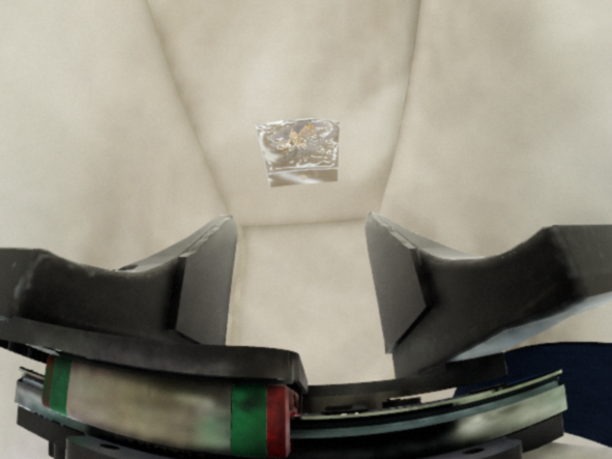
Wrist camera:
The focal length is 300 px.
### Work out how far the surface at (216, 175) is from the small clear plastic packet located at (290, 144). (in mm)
My estimate is 73mm.

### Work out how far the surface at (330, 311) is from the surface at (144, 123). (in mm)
My estimate is 203mm.

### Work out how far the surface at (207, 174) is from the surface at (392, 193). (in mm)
My estimate is 143mm.

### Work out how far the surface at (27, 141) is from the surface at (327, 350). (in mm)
My estimate is 227mm.

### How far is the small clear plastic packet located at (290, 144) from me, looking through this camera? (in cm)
Depth: 19.7cm.

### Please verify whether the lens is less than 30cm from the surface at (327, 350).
yes

